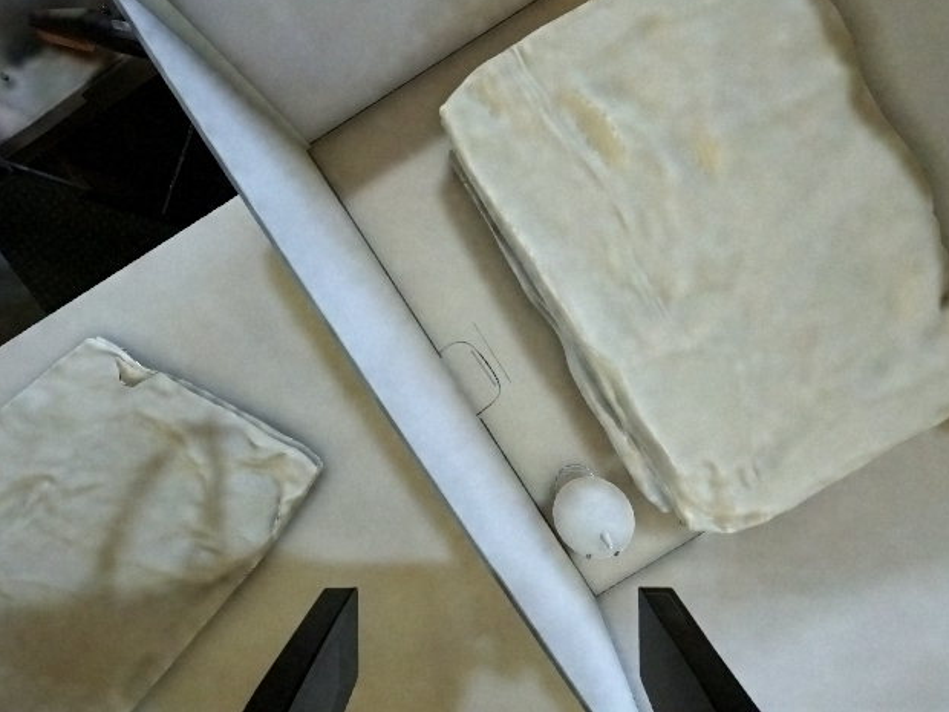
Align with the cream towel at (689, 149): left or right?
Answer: Measured against the claw, the cream towel at (689, 149) lies right.
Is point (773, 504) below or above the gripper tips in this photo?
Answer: In the photo, point (773, 504) is above the gripper tips.
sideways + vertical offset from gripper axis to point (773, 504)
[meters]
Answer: In the gripper frame, pointing the fingers straight at point (773, 504) calls for a shift of 0.159 metres to the right and 0.027 metres down.
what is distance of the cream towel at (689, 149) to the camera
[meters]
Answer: The estimated depth of the cream towel at (689, 149) from the camera is 0.198 metres.
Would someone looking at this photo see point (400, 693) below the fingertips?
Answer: Yes.
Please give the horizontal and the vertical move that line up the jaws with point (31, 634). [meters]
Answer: Aiming the tool tip at point (31, 634) without moving forward requires 0.319 metres to the left and 0.138 metres down.
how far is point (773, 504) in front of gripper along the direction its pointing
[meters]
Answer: The approach-axis offset between the TCP and point (773, 504) is 0.121 metres.
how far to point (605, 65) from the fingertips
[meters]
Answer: Point (605, 65) sits 0.242 metres from the gripper's fingertips.
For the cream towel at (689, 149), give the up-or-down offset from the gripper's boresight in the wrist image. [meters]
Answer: The vertical component of the cream towel at (689, 149)'s offset from the gripper axis, in the wrist image, is 0.166 metres up.
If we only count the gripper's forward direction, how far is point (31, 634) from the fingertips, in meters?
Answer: Along the tool axis, point (31, 634) sits beyond the tool tip by 0.169 metres.
